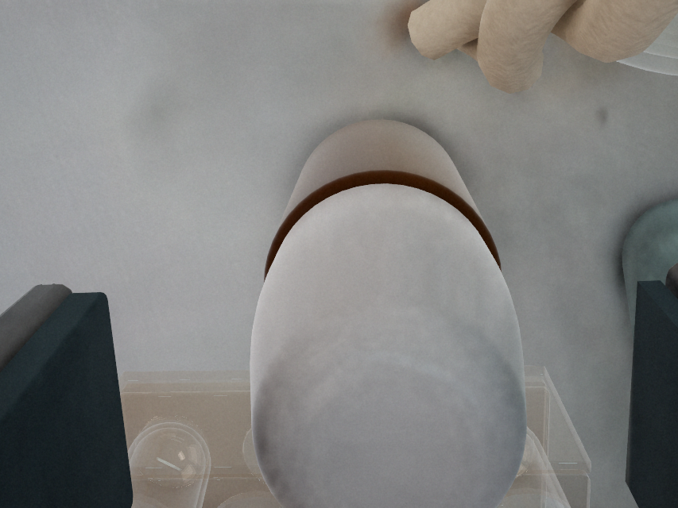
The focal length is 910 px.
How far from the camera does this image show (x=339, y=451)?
75 millimetres

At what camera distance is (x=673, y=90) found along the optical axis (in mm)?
169

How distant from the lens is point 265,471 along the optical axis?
0.257ft

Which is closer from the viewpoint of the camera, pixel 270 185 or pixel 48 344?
pixel 48 344

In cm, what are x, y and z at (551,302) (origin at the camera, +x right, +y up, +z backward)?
(4.2, -1.0, -18.0)

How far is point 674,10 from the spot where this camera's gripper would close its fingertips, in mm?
50

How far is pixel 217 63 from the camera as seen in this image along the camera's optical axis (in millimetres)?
170

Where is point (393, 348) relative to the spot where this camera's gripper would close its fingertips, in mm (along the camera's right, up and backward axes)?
(1, 5, 10)

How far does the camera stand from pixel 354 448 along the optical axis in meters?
0.075

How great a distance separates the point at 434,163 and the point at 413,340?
0.208 feet

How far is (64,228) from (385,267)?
11.3 cm

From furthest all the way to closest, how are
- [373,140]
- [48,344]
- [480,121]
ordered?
1. [480,121]
2. [373,140]
3. [48,344]

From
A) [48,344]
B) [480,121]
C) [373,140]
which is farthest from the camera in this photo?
[480,121]

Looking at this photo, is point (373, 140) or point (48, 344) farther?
point (373, 140)

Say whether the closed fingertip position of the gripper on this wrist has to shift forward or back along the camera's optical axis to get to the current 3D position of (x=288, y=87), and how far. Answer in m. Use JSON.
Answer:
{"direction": "forward", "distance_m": 0.088}

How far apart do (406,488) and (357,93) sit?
0.107 metres

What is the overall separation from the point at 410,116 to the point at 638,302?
9.9 cm

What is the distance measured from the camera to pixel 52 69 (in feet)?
0.563

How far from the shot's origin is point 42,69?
172 mm

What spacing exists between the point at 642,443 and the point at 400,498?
0.022m

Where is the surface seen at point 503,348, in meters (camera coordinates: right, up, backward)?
(0.014, -0.008, -0.079)

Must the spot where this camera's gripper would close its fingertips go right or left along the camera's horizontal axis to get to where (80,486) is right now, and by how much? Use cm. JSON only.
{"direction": "left", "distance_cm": 2.3}

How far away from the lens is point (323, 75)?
170 millimetres

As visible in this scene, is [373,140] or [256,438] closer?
[256,438]

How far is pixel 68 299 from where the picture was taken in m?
0.078

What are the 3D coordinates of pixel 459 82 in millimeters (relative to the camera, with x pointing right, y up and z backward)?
(23, 32, -170)
